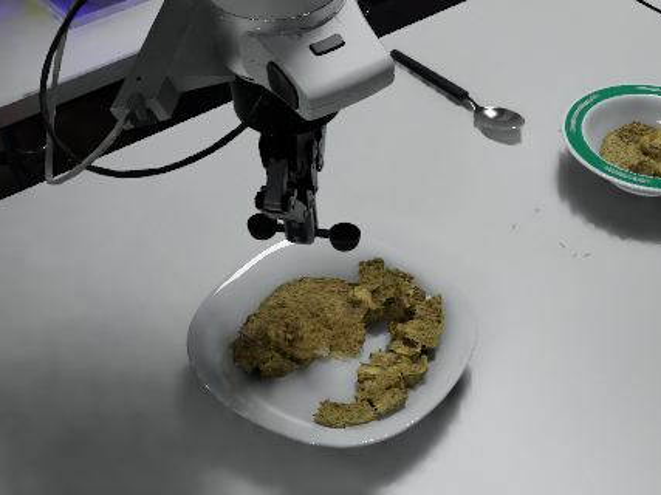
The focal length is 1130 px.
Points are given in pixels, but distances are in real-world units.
Question: The spot at (x=194, y=263) from the spot at (x=441, y=44), distance? Answer in a sentence.
Answer: The estimated distance from the spot at (x=441, y=44) to the spot at (x=194, y=263) is 42.9 centimetres.

Question: So how much further back is the spot at (x=194, y=263) than the spot at (x=542, y=486), then? Answer in a sentence.
Answer: Relative to the spot at (x=542, y=486), the spot at (x=194, y=263) is further back by 17.2 centimetres.

Question: Can you tell how far the spot at (x=441, y=44) is from the camera? Answer in a sentence.
Answer: From the look of it, the spot at (x=441, y=44) is 124.9 centimetres from the camera.

Question: camera to the spot at (x=575, y=311) distance pls
Answer in a sentence.
Answer: From the lens, the spot at (x=575, y=311) is about 94.6 centimetres away.

Question: i need the depth for the spot at (x=458, y=195)
Answer in a sentence.
Answer: The camera is separated from the spot at (x=458, y=195) by 105.7 centimetres.

